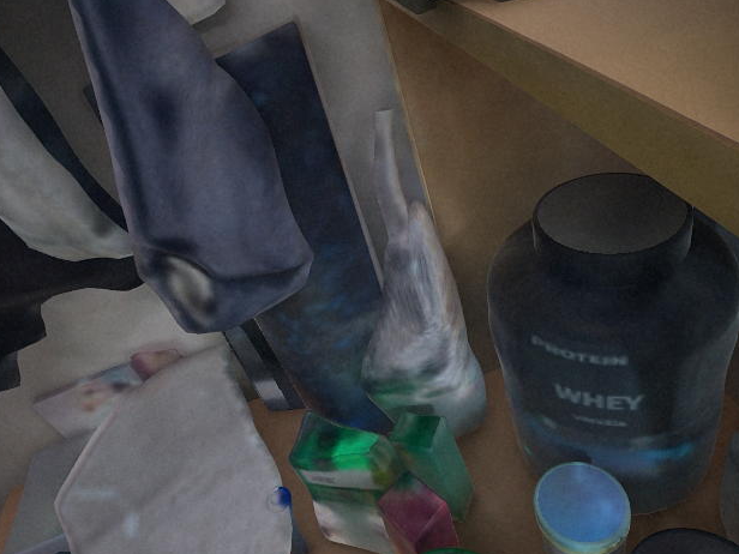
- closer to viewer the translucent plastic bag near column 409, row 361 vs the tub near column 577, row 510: the tub
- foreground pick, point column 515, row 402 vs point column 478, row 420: point column 515, row 402
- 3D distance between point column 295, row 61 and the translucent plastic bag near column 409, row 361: 28 cm
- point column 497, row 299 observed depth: 45 cm
